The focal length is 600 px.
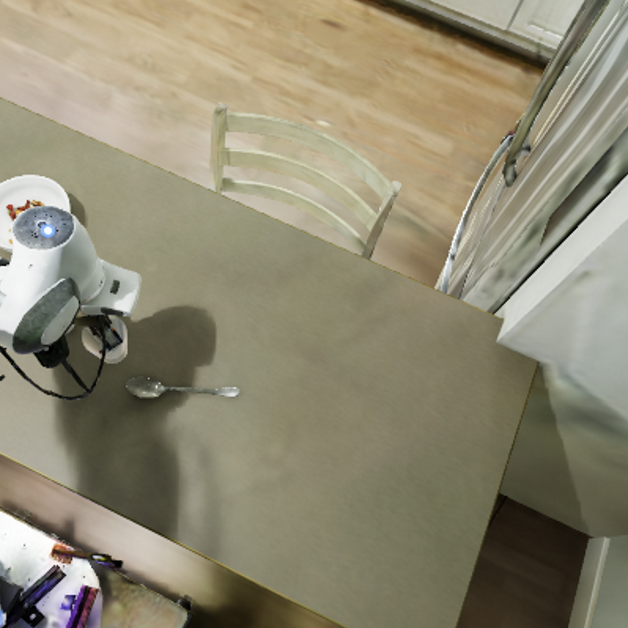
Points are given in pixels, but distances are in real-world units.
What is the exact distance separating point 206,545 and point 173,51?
227.6cm

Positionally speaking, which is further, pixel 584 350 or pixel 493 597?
pixel 493 597

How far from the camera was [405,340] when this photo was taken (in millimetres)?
1180

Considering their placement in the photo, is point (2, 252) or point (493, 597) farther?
point (493, 597)

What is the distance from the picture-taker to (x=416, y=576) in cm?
100.7

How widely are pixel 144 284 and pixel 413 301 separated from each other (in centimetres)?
53.3

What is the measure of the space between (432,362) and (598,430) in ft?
1.503

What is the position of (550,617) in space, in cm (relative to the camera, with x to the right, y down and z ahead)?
(72.5, 93.5, 186.3)

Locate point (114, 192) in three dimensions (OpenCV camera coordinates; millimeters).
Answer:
(-414, -251, 1243)

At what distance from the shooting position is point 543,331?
110.0 cm

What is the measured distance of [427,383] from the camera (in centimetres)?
115.0

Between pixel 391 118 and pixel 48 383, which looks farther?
pixel 391 118

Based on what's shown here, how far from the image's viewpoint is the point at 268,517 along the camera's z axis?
1.018m

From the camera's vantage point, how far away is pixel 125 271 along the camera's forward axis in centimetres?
86.2

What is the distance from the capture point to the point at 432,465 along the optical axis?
1.087 metres

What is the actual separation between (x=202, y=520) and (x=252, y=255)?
516 mm

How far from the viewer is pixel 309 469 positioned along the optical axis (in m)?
1.058
